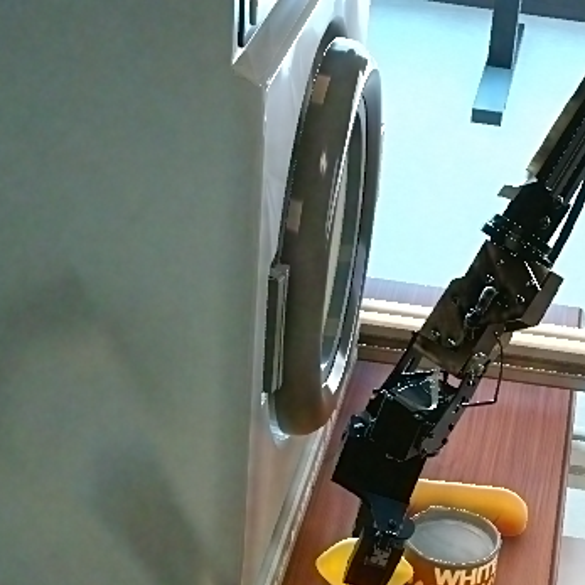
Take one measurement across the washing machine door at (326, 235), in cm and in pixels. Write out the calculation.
Actual span ≈ 24.3 cm
Endpoints: (293, 434), (359, 42)
Span in the image = √((359 − 293)² + (434 − 42)²) = 398 px
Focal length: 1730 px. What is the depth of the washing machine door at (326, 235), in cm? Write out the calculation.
Depth = focal length × actual span ÷ span in the image = 1730 × 24.3 ÷ 398 = 105.6 cm
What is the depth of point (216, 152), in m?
0.883
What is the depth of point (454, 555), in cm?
115.4
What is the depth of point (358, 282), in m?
1.202
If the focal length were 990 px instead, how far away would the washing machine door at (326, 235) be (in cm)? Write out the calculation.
Depth = focal length × actual span ÷ span in the image = 990 × 24.3 ÷ 398 = 60.4 cm
